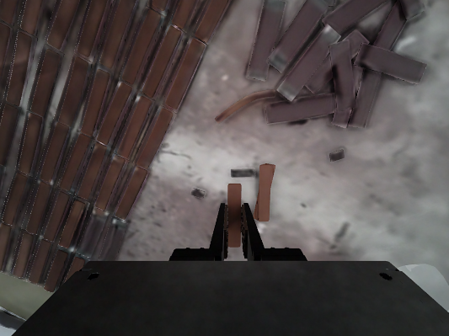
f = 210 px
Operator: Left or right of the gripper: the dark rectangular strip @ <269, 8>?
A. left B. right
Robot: B.
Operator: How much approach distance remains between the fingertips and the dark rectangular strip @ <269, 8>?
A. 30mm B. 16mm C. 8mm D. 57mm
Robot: A.
